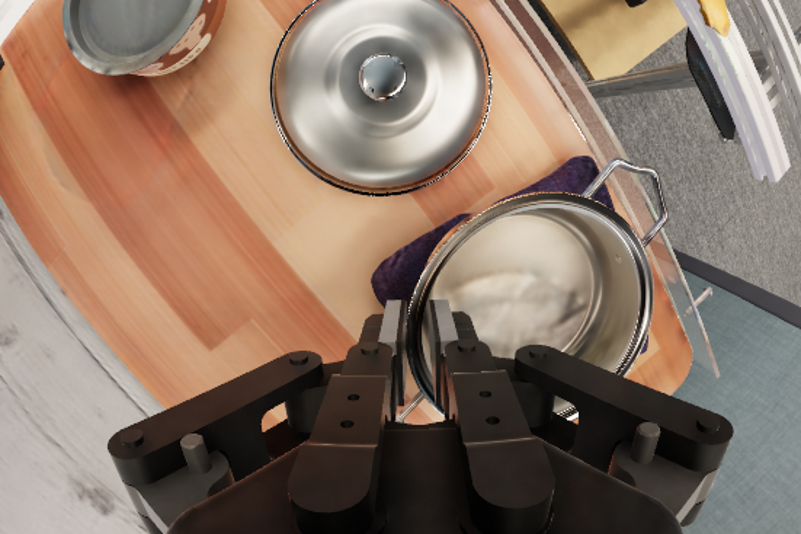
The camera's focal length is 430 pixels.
Q1. Forward gap along the approach axis between gripper tips and the silver pot lid at (381,102), in cm? Roughly is fine. Number only.
A1. 2

Q2. Would lining up on the silver pot lid at (381,102) mean heading right? Write 1 for yes and 0 for no.
A2. 0

Q3. What's the end-effector-frame vertical offset between the gripper's line and the silver pot lid at (381,102), in cm? Roughly is fine. Number only. Positive means up.
A3. +8

